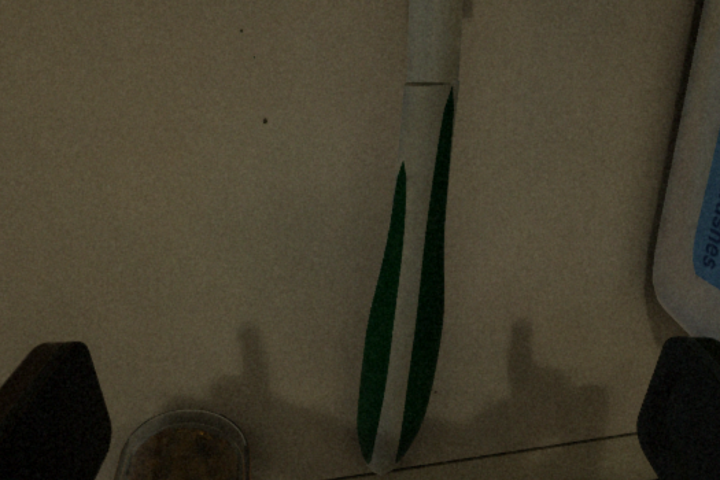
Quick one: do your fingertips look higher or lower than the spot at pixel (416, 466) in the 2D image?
higher

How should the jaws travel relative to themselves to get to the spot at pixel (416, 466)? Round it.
1in to the right / 5in down / 3in forward

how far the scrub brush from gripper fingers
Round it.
about 2in

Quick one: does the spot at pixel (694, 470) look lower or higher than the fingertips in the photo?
lower

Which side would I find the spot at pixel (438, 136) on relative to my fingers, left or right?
right

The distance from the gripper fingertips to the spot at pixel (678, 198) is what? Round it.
about 6in

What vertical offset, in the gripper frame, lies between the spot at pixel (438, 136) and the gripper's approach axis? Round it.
1in up

